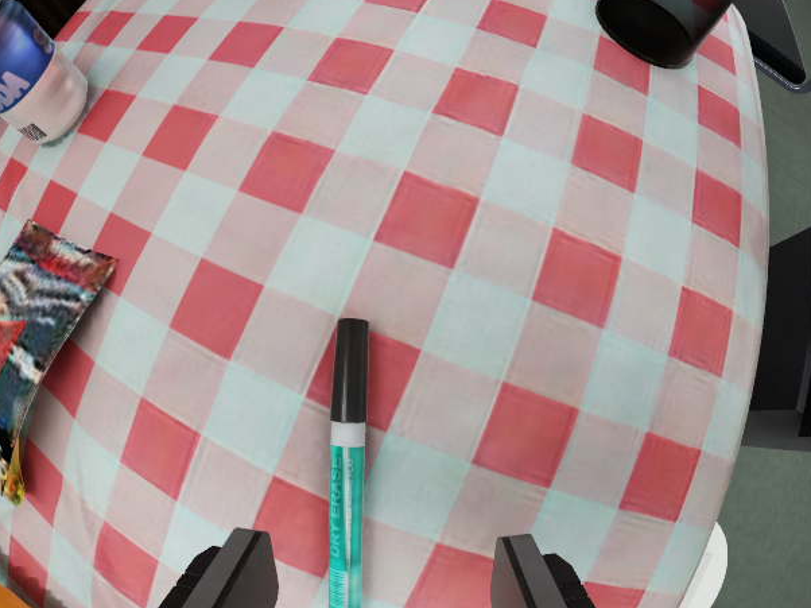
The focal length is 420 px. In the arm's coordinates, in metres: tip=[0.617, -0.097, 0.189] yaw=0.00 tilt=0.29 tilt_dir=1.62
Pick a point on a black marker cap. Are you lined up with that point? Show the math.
Black marker cap: pixel (345, 349)
Where the gripper would land: (397, 480)
Error right in the image ≈ -0.021 m
Error up in the image ≈ 0.058 m
Image right, in the arm's axes = (cos(yaw), sin(yaw)) = (cos(0.00), sin(0.00)) = (1.000, 0.000)
Image up, in the arm's axes = (-sin(yaw), cos(yaw)) = (0.000, 1.000)
Move = error right × image right + error up × image up = -0.021 × (1.000, 0.000) + 0.058 × (0.000, 1.000) = (-0.021, 0.058) m
New position = tip + move = (0.617, -0.097) + (-0.021, 0.058) = (0.596, -0.039) m
Length of the move = √((-0.021)² + 0.058²) = 0.062 m
Lined up (within 0.02 m)? 0.062 ≥ 0.02, so no
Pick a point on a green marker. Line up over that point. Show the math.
Green marker: pixel (350, 504)
Where the gripper would land: (397, 480)
Error right in the image ≈ -0.019 m
Error up in the image ≈ -0.008 m
Image right, in the arm's axes = (cos(yaw), sin(yaw)) = (cos(0.00), sin(0.00)) = (1.000, 0.000)
Image up, in the arm's axes = (-sin(yaw), cos(yaw)) = (0.000, 1.000)
Move = error right × image right + error up × image up = -0.019 × (1.000, 0.000) + (-0.008) × (0.000, 1.000) = (-0.019, -0.008) m
New position = tip + move = (0.617, -0.097) + (-0.019, -0.008) = (0.598, -0.105) m
Length of the move = √((-0.019)² + (-0.008)²) = 0.021 m
Lined up before moving (within 0.02 m)? 0.021 ≥ 0.02, so no
